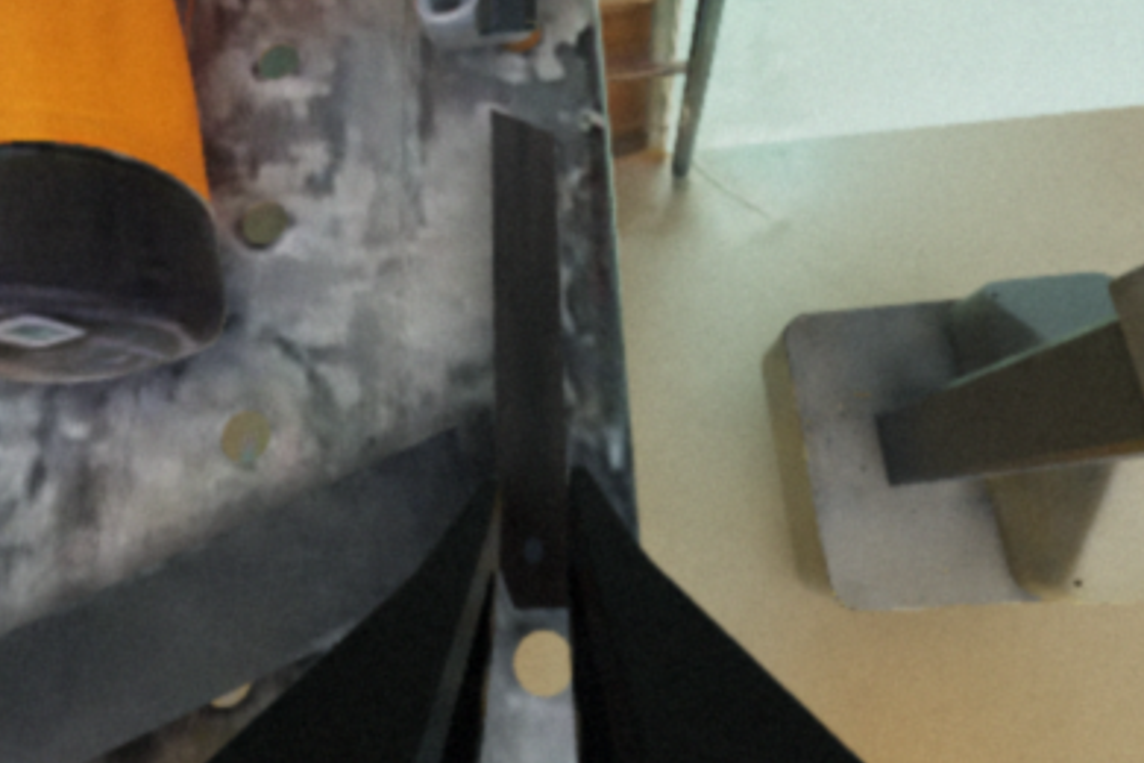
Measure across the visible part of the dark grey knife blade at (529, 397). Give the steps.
Physical size ≈ 9.9 cm
Edge pixels: (523, 120), (535, 610)
Size in pixels = √((535 - 523)² + (610 - 120)²) = 490 px
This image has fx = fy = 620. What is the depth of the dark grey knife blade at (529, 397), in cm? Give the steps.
Depth = focal length × physical size / size in pixels = 620 × 9.9 / 490 = 12.5 cm
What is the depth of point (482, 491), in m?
0.104
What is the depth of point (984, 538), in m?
0.991
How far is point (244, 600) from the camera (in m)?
0.126
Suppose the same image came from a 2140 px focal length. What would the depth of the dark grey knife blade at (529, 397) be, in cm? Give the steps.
Depth = focal length × physical size / size in pixels = 2140 × 9.9 / 490 = 43.2 cm
